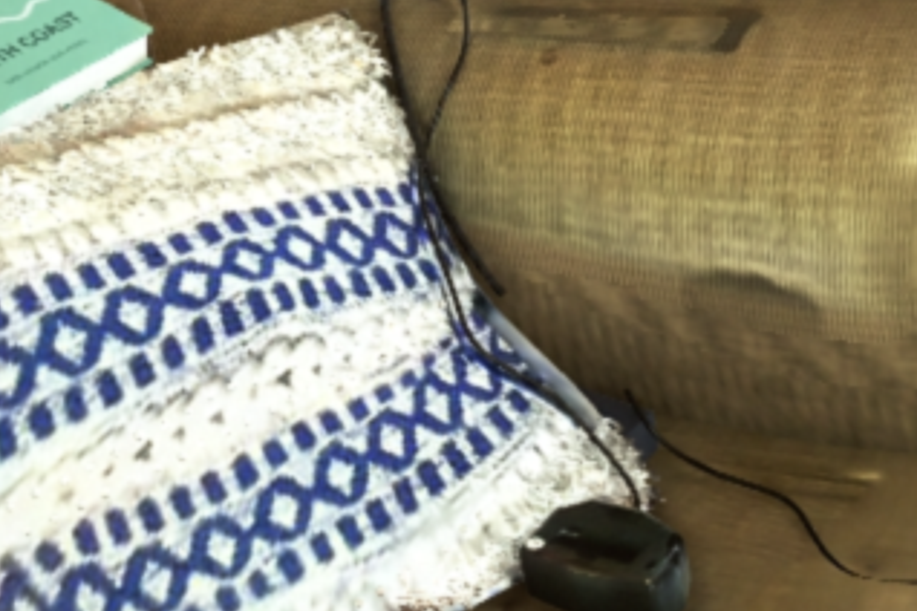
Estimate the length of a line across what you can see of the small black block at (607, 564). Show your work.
Real size ≈ 9.7 cm
Edge pixels: (522, 545), (688, 582)
Apparent size = √((688 − 522)² + (582 − 545)²) = 170 px
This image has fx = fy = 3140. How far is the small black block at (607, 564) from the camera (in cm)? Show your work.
Distance from the camera = focal length × real size / apparent size = 3140 × 9.7 / 170 = 179.2 cm
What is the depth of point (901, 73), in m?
1.826
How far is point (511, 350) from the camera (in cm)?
187.3
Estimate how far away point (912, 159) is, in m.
1.789
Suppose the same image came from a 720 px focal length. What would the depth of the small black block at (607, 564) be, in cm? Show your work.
Distance from the camera = focal length × real size / apparent size = 720 × 9.7 / 170 = 41.1 cm
